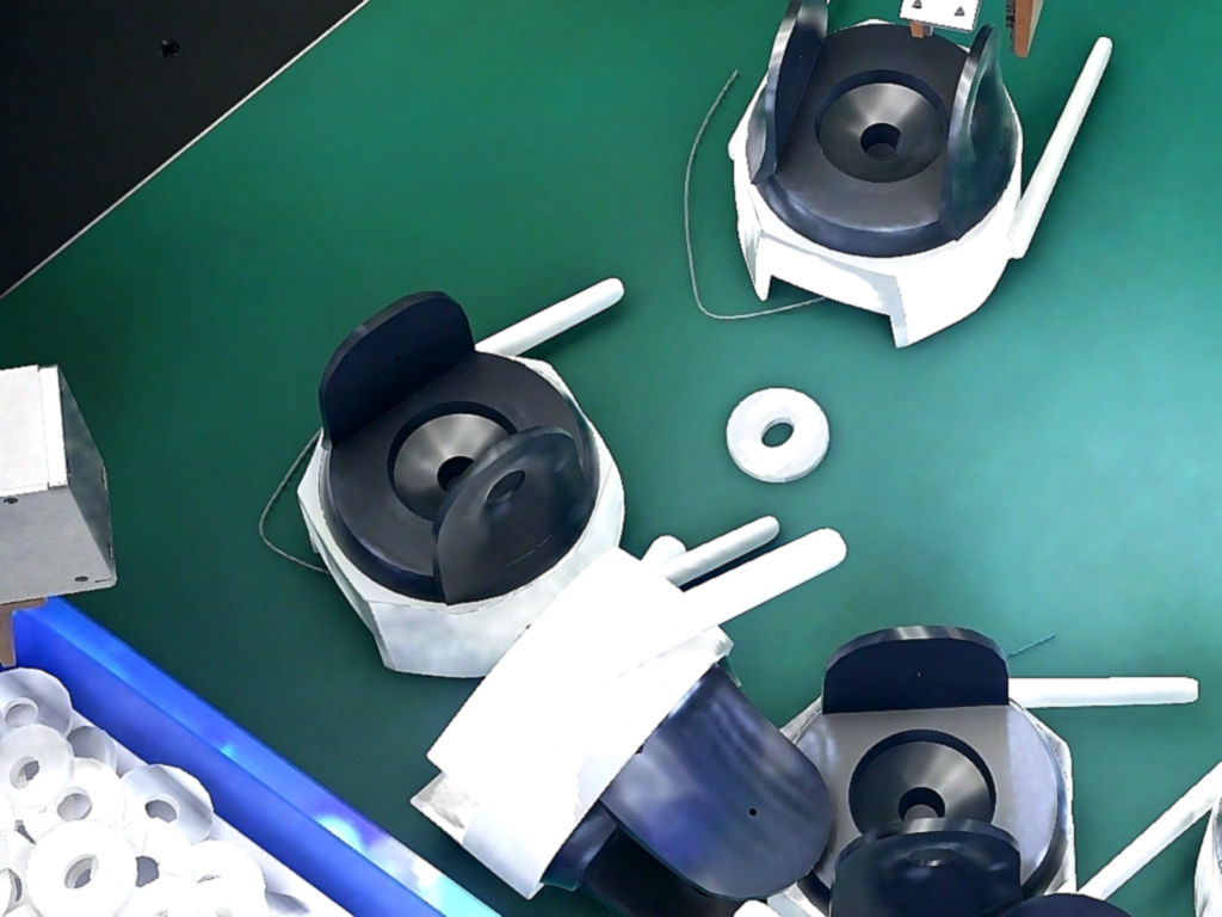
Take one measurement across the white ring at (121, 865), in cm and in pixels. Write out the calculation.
Actual span ~ 4.3 cm
Opposite edges: (26, 868), (137, 868)
Apparent span = 137 - 26 = 111 px
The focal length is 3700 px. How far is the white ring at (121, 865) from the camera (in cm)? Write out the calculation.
Depth = focal length * actual span / apparent span = 3700 * 4.3 / 111 = 143.3 cm
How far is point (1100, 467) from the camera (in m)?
1.540
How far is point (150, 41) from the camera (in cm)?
212.2
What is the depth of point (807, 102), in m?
1.547
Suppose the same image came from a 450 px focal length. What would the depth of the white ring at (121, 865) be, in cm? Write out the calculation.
Depth = focal length * actual span / apparent span = 450 * 4.3 / 111 = 17.4 cm
